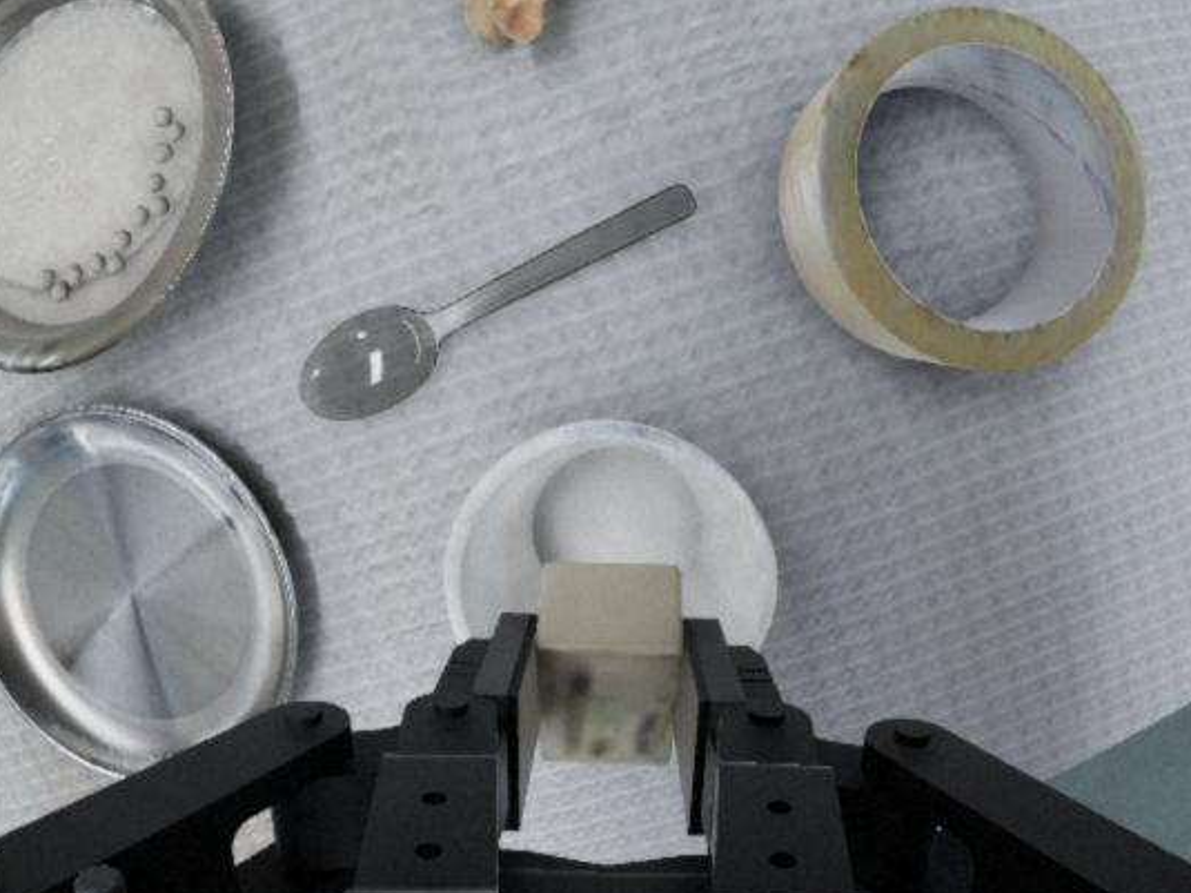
greater camera distance (the grey spoon at pixel (372, 350), the yellow tape roll at pixel (1060, 114)) - The grey spoon
farther of the small beige block at pixel (588, 698) and the steel plate at pixel (114, 533) - The steel plate
d(the yellow tape roll at pixel (1060, 114), the steel plate at pixel (114, 533)) - 0.334 meters
the small beige block at pixel (588, 698) span across - 0.023 meters
